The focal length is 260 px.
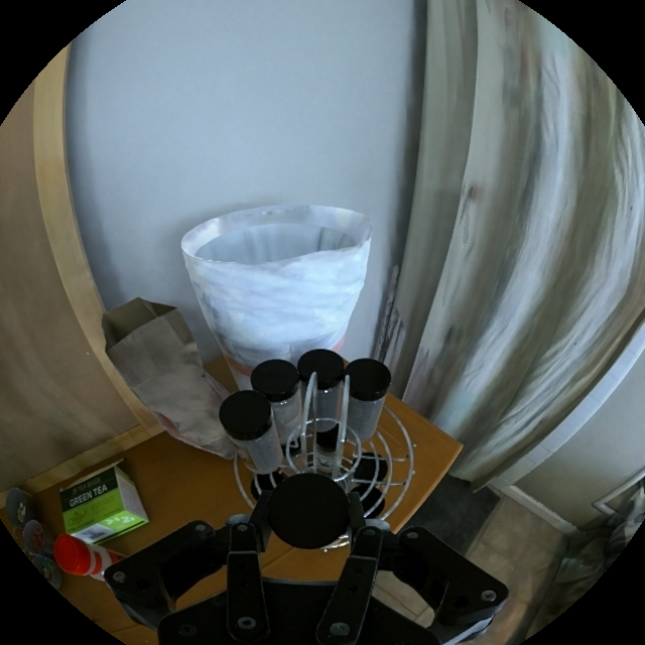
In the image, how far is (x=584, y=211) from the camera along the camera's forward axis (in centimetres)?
36.2

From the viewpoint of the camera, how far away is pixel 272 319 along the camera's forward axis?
0.813 feet

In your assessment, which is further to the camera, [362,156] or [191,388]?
[362,156]

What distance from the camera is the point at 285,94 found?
15.14 inches

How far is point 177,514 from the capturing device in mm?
280

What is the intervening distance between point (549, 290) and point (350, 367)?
2.264 feet

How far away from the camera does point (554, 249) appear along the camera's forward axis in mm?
474

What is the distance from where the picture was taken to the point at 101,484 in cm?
23.4

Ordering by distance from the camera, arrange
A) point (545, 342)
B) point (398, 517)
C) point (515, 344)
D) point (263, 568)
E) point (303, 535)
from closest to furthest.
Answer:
point (303, 535)
point (263, 568)
point (398, 517)
point (545, 342)
point (515, 344)

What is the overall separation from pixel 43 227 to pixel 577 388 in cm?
118.5

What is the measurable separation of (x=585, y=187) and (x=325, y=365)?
75.0 cm

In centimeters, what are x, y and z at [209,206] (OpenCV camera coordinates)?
(-21.3, -21.9, 42.3)

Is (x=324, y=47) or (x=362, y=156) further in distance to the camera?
(x=362, y=156)

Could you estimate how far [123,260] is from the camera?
355mm

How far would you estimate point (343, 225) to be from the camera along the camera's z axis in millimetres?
359

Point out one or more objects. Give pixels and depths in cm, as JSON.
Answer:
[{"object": "white bin", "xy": [262, 256], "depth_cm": 41.3}, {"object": "wire spice rack", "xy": [338, 478], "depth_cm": 20.5}, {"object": "spice jar", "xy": [296, 504], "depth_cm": 11.4}, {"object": "green box", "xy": [97, 502], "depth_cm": 20.8}, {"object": "paper bag", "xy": [160, 334], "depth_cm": 21.6}]

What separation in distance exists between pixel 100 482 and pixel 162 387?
0.236 m

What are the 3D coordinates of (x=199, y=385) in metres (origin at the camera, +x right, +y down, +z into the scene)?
(-0.137, 0.070, 0.262)
